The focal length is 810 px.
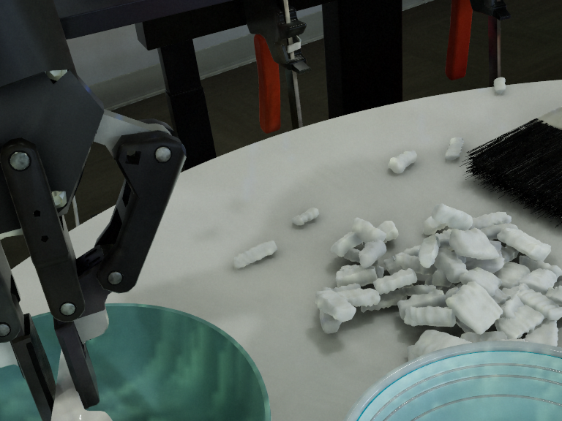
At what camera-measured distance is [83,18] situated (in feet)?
2.11

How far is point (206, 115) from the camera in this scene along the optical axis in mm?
1854

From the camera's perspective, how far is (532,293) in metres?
0.43

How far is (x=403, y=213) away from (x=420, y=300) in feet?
0.37

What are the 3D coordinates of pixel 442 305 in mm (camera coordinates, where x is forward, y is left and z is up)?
(433, -87, -51)

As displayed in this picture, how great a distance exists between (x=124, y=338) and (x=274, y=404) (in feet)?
0.27

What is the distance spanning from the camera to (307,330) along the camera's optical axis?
44.8cm

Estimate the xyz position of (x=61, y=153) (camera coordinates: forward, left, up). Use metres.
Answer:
(0.265, 0.072, 0.019)

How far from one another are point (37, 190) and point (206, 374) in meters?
0.14

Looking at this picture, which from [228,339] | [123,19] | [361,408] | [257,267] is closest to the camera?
[361,408]

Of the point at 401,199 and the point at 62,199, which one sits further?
the point at 401,199

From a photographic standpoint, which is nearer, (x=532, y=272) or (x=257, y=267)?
(x=532, y=272)

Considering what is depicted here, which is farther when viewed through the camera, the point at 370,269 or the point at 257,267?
the point at 257,267

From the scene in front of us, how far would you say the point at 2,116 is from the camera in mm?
255

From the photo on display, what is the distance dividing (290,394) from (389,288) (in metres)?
0.09

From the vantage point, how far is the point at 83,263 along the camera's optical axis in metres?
0.29

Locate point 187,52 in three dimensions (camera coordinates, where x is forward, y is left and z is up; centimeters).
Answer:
(177.2, 20.5, 34.8)

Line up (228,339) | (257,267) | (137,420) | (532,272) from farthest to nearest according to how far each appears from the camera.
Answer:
(257,267), (532,272), (137,420), (228,339)

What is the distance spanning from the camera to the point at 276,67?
2.519 ft

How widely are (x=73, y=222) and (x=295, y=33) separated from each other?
1.53 m

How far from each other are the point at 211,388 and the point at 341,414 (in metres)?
0.07

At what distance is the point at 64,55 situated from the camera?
25.4cm

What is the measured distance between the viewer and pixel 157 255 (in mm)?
533
